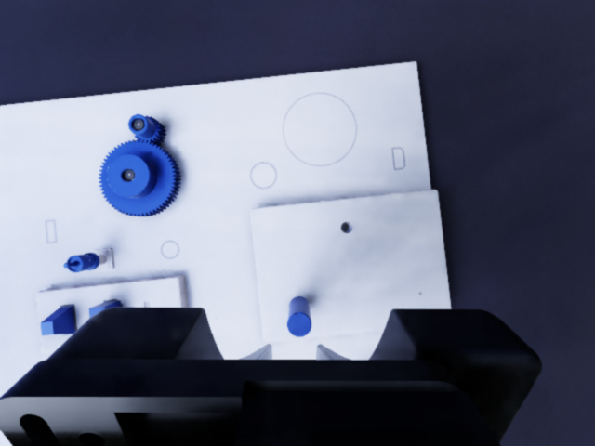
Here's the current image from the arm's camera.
What's the sideways correction so the jaws line up with point (582, 284)?
Answer:
right: 25.0 centimeters
What's the sideways correction so the jaws line up with the small blue gear?
Answer:
left: 11.2 centimeters
What's the sideways correction so the jaws line up with the blue peg @ (298, 319)?
Answer:
right: 0.3 centimeters
What's the sideways correction so the jaws line up with point (506, 312)?
Answer:
right: 18.3 centimeters
What's the sideways correction so the jaws line up with point (296, 309)?
Answer:
right: 0.1 centimeters
Need depth of the small blue gear from the camera.
Answer:
19.1 centimeters
Based on the hand-eye camera, up or down to aim at the small blue gear?
Answer:
up
Looking down the gripper's axis, how far ahead of the tips is point (506, 312)?
Answer:
5.9 centimeters
